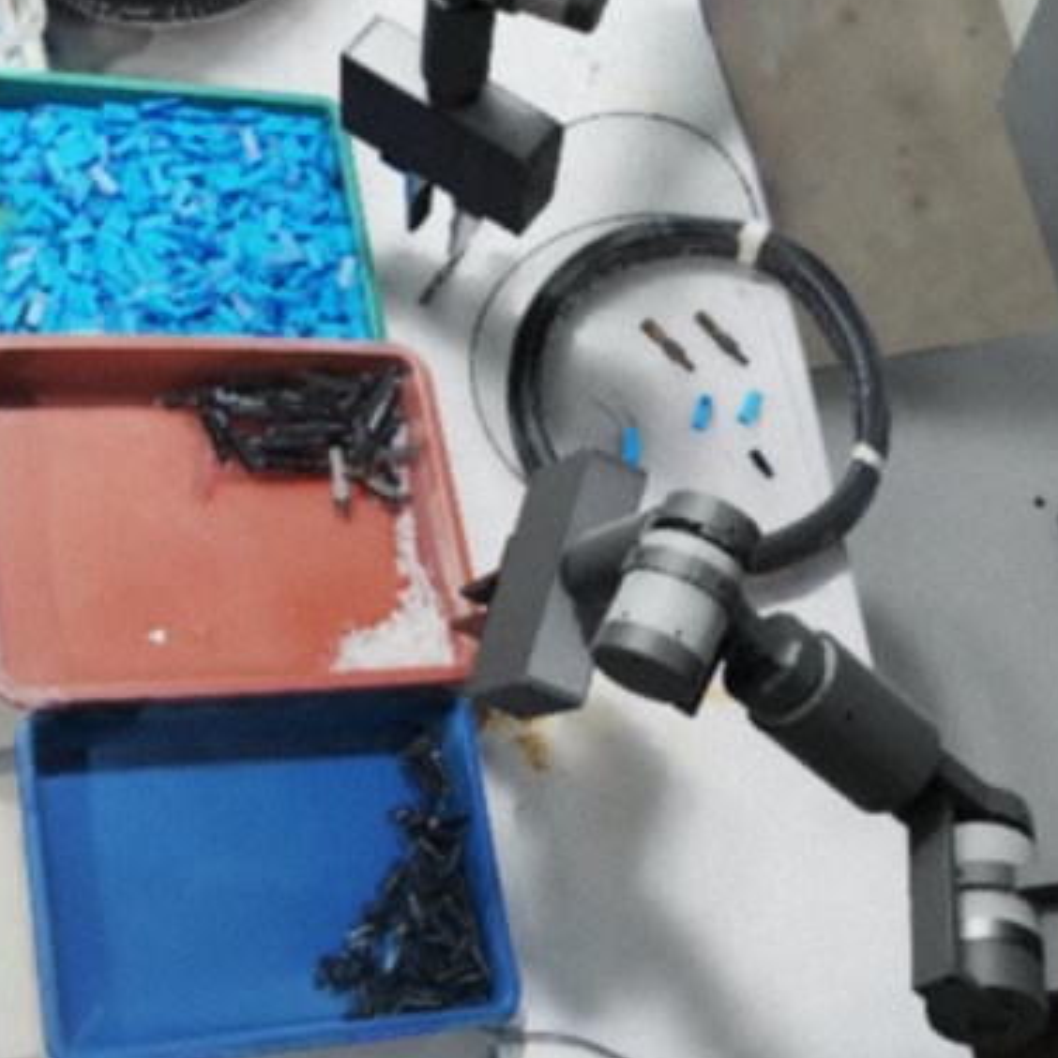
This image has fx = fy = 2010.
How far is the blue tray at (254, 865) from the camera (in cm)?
135.7
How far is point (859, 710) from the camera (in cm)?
109.8
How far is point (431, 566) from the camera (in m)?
1.452
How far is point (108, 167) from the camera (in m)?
1.502
